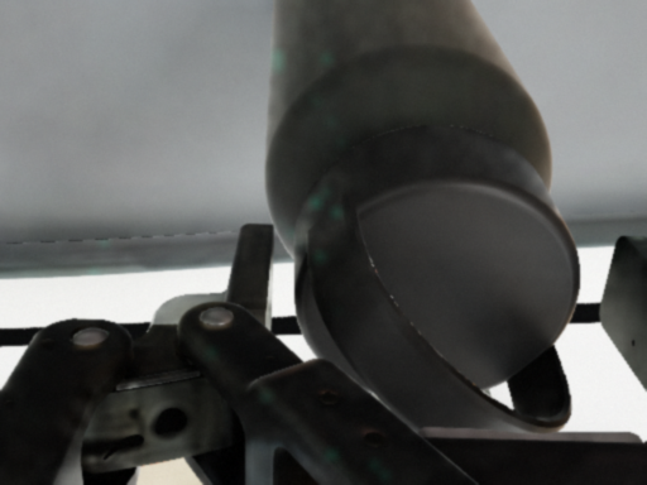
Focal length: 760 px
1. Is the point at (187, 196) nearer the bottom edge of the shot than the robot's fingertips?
No
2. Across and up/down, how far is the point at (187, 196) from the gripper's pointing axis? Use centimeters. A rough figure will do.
9 centimeters left / 8 centimeters down
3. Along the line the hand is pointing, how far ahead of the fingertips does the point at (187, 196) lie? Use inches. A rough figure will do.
9 inches
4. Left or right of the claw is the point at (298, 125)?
Left
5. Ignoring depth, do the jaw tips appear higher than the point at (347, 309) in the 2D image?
Yes
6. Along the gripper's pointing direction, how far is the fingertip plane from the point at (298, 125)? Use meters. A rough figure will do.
0.02 meters
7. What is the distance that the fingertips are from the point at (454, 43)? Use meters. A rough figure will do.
0.05 meters
